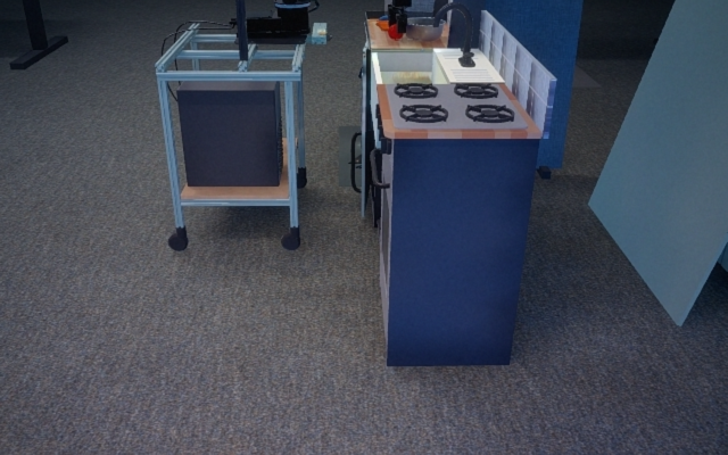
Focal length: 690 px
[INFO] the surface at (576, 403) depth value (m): 1.4
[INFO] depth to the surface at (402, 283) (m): 1.4
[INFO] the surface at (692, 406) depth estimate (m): 1.4
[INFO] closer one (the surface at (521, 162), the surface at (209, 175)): surface at (521, 162)
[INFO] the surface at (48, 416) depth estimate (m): 1.3
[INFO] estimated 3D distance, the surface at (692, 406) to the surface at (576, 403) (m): 0.2
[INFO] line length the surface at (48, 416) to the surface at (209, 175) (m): 0.7
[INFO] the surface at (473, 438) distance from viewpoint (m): 1.3
